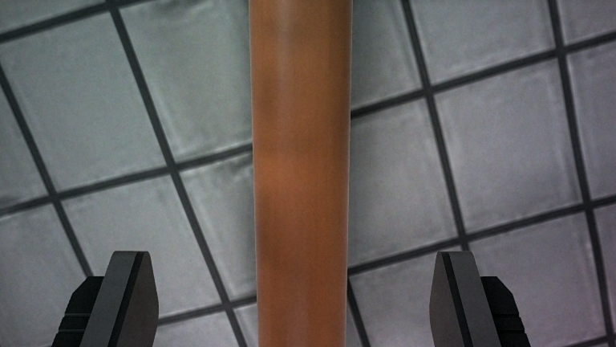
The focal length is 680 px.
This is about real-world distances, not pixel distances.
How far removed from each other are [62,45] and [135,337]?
0.091m

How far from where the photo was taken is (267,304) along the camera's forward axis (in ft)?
0.614

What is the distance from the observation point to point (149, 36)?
0.184 metres

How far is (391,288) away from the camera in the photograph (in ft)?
0.692

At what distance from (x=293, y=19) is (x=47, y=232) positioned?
10.3 cm

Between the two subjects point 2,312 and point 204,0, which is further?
point 2,312

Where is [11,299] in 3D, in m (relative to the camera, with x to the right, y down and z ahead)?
(-0.092, 0.039, 0.212)

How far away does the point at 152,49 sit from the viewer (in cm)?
18.5

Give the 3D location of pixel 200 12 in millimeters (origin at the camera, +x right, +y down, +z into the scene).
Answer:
(-29, -43, 183)

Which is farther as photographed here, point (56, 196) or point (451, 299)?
point (56, 196)

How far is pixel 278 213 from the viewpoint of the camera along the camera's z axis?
0.577 feet

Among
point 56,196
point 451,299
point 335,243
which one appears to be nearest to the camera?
point 451,299

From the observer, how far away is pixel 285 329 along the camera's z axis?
186 millimetres

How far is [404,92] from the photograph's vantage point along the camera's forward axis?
0.629 feet

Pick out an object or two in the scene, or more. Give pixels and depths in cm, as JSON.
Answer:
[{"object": "wooden stick", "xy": [312, 166], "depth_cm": 17.1}]

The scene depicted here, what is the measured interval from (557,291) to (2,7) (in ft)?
0.596

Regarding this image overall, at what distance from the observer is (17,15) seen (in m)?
0.185

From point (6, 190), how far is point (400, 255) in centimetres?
11.9
